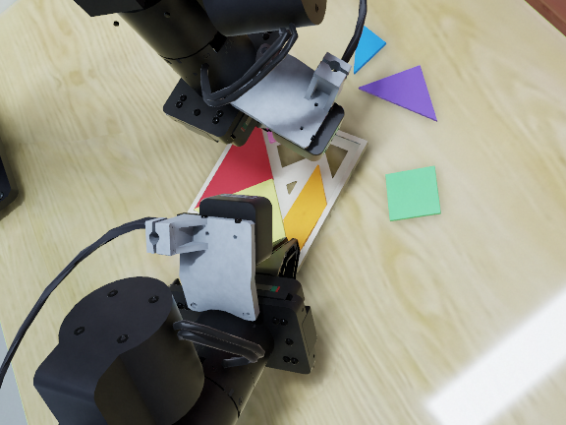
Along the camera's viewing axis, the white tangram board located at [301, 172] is 0.488 metres out.
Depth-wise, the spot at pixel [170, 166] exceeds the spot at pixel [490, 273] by 0.150 metres.
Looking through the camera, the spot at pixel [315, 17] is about 0.321 metres away.
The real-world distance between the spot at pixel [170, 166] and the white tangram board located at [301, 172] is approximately 0.143 metres.
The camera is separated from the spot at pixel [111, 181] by 0.576 metres.
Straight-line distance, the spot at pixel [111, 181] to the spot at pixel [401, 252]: 0.311 metres.
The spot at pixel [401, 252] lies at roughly 0.433 metres from the camera.
